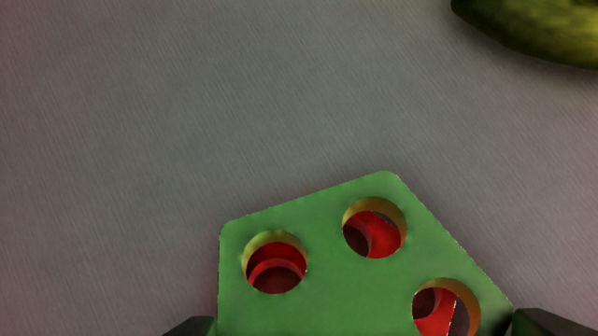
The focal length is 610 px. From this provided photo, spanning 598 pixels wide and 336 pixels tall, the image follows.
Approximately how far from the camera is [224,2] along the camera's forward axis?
6.99 inches

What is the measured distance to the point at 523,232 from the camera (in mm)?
149

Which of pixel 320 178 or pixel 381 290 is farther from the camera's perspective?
pixel 320 178

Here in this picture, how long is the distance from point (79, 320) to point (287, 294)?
0.202ft

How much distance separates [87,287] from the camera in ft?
0.477

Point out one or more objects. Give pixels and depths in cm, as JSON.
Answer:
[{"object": "green pentagon block", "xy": [345, 286], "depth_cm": 10.7}]

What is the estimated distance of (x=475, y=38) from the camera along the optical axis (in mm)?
171

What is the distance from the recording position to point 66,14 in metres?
0.177

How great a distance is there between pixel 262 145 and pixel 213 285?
38 mm

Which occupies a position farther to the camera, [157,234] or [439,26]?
[439,26]

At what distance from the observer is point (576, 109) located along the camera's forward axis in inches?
6.38

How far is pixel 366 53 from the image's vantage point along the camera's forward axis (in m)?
0.170

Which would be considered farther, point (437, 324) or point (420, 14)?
point (420, 14)

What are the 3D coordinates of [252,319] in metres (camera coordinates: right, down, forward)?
(-0.008, 0.026, 0.105)

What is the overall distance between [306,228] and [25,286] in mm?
76

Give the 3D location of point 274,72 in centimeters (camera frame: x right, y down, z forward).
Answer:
(-0.7, -2.6, 16.8)

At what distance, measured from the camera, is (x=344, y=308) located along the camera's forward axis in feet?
0.347

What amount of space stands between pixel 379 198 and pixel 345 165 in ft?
0.141
